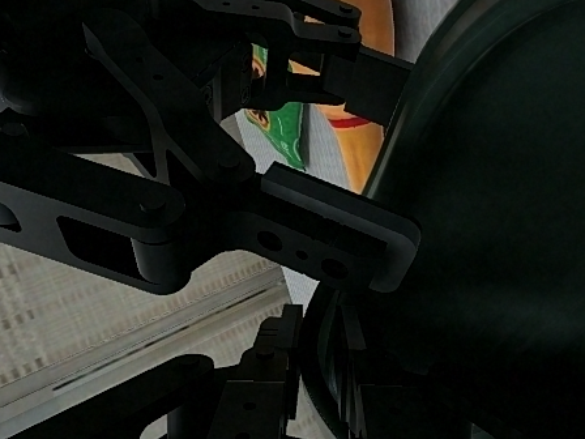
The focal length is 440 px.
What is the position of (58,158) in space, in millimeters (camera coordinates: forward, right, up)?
(92, -48, 13)

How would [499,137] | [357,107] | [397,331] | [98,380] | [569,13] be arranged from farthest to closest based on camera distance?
[98,380] → [397,331] → [357,107] → [499,137] → [569,13]

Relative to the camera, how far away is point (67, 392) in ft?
1.964

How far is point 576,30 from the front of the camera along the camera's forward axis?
87 mm

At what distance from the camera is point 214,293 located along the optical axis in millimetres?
684

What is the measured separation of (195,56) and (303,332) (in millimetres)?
92

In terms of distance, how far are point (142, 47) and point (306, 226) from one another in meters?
0.065

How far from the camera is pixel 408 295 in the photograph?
0.167 meters

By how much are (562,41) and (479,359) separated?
0.436ft

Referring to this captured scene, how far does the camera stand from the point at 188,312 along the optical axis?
26.25 inches

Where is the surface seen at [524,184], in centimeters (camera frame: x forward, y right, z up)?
(11.6, 6.3, 0.9)

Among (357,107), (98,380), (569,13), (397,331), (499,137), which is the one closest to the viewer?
(569,13)

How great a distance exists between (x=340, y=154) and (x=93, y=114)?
281 millimetres

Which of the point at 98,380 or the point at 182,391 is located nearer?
the point at 182,391

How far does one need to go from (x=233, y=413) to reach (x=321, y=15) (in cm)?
13.6

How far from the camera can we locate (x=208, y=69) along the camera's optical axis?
12.5 cm

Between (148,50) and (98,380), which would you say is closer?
(148,50)

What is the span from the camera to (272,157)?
49.5 cm

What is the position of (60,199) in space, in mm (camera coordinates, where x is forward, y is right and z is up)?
(85, -44, 4)

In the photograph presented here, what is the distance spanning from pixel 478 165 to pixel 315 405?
3.41 inches

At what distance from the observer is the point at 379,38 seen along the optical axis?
255 millimetres

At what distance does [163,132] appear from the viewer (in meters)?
0.103

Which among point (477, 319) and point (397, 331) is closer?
point (477, 319)
